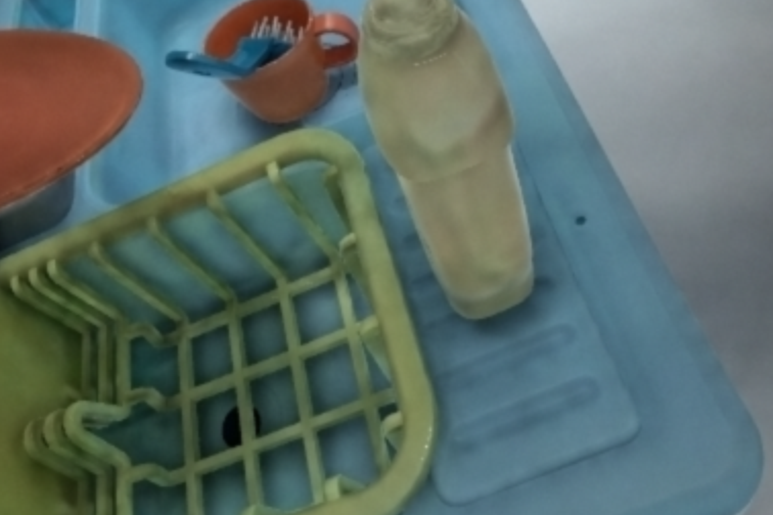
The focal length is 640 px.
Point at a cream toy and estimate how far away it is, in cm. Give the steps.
Position in the image: (422, 123)
Edge pixels: (384, 155), (510, 107)
Size in pixels = √((510 - 384)² + (155 - 107)²) = 135 px
Physical size ≈ 2.7 cm
Depth = focal length × physical size / size in pixels = 640 × 2.7 / 135 = 12.8 cm
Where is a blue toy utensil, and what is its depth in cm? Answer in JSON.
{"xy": [254, 50], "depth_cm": 30.6}
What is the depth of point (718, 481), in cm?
14.4
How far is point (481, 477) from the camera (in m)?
0.158
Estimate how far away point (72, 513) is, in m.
0.232
